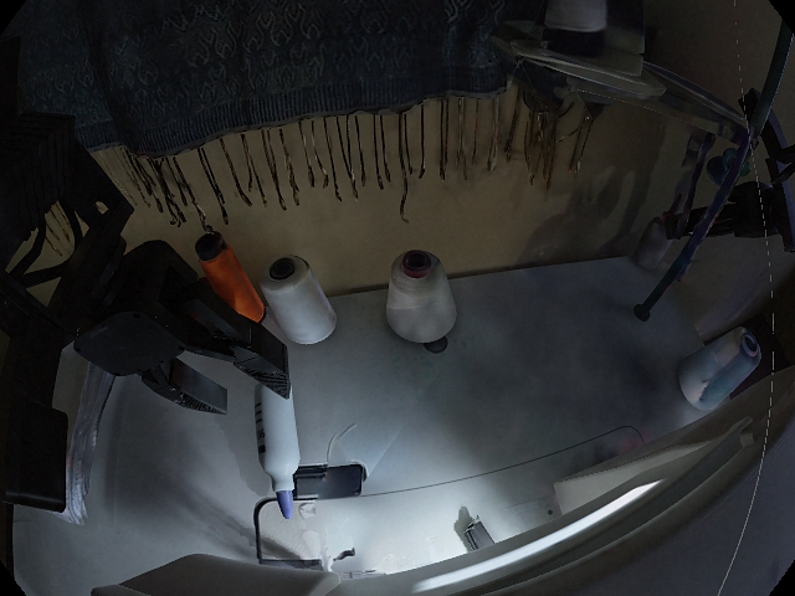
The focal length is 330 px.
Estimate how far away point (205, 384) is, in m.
0.25
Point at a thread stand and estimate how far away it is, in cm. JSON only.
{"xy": [713, 117], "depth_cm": 14.3}
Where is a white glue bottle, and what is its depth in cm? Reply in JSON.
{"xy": [277, 443], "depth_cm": 25.5}
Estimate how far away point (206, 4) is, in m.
0.13
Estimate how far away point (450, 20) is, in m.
0.17
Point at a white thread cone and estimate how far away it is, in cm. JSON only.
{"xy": [421, 303], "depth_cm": 31.2}
